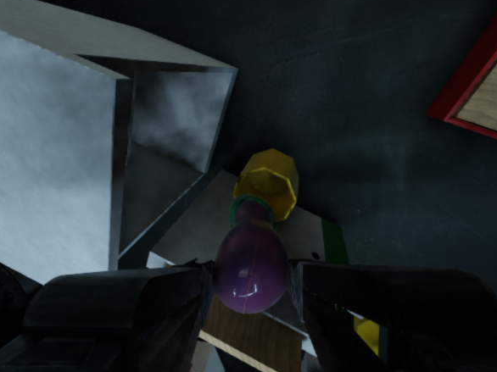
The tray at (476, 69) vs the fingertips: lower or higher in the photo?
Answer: higher
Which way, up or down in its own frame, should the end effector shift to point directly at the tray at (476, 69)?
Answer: up
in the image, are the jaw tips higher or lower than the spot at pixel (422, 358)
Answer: higher
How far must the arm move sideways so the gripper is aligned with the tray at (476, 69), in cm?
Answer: 15.1 centimetres right
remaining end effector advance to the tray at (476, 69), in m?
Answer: 0.031 metres
